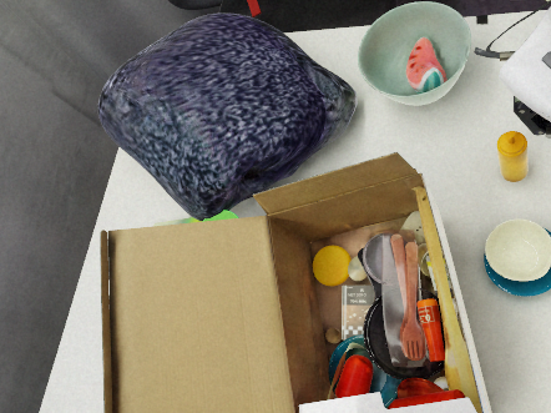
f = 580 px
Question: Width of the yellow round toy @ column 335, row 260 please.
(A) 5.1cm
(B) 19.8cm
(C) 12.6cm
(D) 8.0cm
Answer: A

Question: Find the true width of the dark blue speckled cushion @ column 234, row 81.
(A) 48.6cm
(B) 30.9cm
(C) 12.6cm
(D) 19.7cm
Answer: B

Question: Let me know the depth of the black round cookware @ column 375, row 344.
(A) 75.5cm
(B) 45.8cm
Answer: A

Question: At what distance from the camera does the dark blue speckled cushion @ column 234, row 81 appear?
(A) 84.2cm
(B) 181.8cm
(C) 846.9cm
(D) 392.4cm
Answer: A

